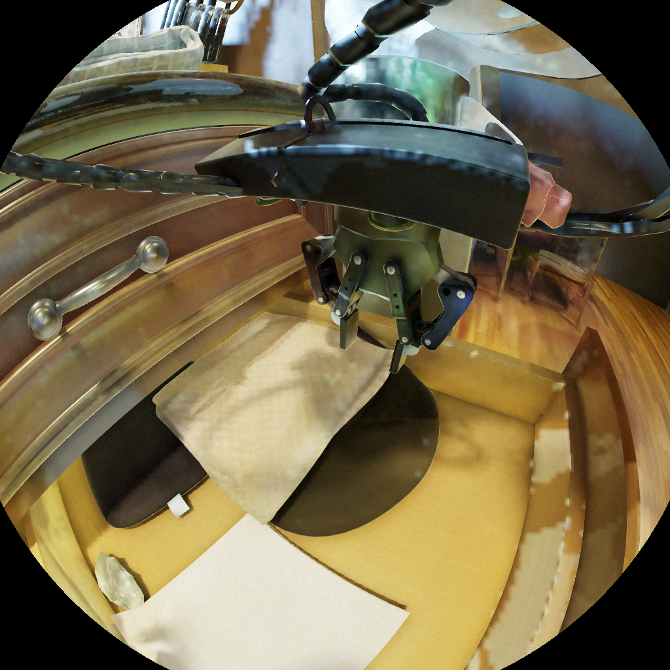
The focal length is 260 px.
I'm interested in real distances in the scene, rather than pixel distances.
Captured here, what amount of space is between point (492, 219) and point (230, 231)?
19.9cm

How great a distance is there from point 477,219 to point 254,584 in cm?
23.7

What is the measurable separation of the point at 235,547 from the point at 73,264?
0.227 meters

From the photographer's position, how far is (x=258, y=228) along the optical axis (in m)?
0.206

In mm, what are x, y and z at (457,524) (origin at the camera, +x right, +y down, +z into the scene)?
(101, 157, 156)

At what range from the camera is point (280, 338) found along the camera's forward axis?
0.309 m

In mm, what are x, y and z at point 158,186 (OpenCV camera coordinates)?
(-71, -60, 74)

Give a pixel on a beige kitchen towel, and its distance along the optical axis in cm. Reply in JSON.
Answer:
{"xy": [269, 365], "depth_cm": 26.6}

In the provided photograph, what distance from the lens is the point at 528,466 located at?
7.23 inches

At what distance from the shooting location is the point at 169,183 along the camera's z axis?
0.074m

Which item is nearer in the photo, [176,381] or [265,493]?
[265,493]

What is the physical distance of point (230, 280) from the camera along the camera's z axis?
0.198m

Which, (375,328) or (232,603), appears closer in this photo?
(232,603)

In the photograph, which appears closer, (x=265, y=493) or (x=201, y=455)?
(x=265, y=493)

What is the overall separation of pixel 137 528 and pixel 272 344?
26.1 centimetres

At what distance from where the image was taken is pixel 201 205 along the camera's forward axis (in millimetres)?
153

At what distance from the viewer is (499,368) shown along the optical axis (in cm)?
22.0

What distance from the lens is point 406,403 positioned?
237mm
